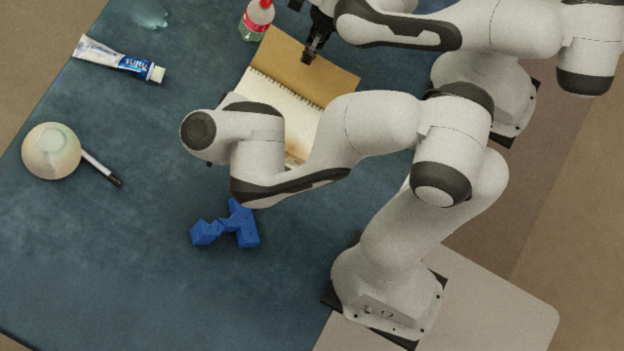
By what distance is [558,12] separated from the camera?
4.00 meters

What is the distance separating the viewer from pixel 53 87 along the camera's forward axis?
440.6 cm

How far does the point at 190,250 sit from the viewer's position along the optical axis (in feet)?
14.26

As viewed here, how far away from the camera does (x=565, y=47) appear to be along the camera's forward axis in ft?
13.21

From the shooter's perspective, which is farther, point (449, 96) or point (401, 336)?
point (401, 336)

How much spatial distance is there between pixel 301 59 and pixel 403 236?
1.787 feet

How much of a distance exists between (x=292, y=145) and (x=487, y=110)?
0.72 m

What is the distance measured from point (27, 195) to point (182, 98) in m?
0.38

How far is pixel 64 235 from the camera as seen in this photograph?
4291mm

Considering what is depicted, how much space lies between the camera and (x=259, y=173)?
3978 mm

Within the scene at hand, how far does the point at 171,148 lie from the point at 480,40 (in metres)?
0.71

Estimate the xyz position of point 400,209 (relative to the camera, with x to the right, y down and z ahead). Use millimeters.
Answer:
(155, 59, 4020)

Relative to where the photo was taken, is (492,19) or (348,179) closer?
(492,19)

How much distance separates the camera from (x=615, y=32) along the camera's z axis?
4.01 metres

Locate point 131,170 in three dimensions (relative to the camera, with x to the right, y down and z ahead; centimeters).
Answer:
(-34.5, -1.0, 437.9)

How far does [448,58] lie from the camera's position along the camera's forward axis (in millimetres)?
4566
